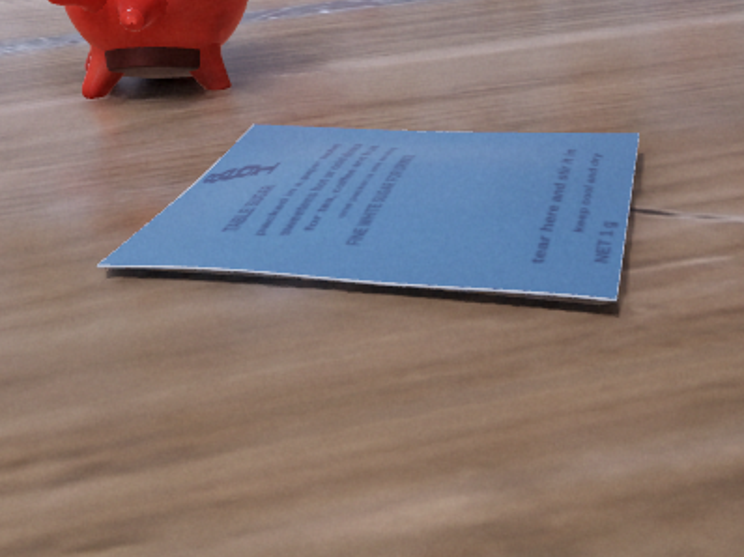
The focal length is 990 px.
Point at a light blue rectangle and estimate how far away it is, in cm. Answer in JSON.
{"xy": [436, 228], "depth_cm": 15.2}
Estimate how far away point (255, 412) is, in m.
0.117
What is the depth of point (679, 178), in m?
0.173
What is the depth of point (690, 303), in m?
0.132
